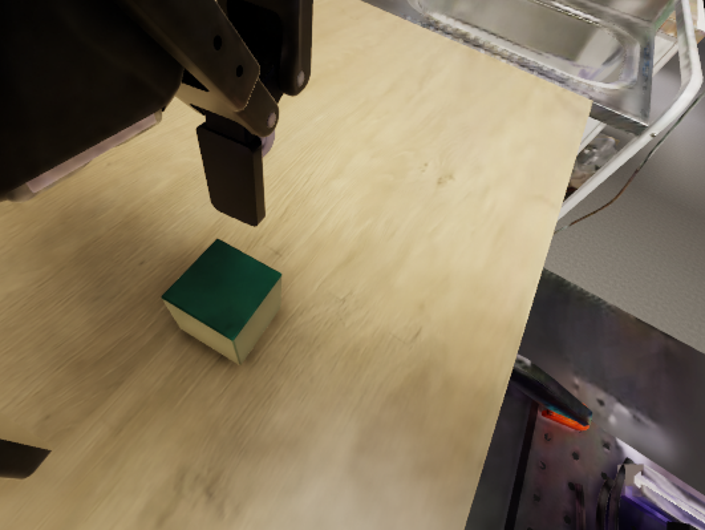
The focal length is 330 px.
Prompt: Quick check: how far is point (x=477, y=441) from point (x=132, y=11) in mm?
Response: 263

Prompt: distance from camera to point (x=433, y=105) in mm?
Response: 434

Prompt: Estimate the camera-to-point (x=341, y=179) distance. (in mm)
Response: 328

